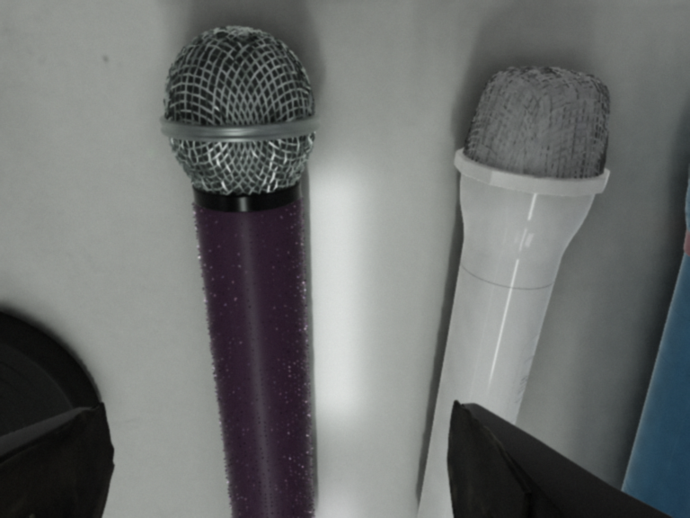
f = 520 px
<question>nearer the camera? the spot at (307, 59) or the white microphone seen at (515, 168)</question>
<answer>white microphone seen at (515, 168)</answer>
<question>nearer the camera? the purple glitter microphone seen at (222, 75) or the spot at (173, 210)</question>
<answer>purple glitter microphone seen at (222, 75)</answer>
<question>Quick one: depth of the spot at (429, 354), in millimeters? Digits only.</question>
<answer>237</answer>
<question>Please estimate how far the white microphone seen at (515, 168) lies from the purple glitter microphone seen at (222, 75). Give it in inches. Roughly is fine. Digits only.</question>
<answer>4</answer>
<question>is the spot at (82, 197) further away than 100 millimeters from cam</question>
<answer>Yes</answer>
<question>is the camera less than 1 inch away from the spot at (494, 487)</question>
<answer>No</answer>
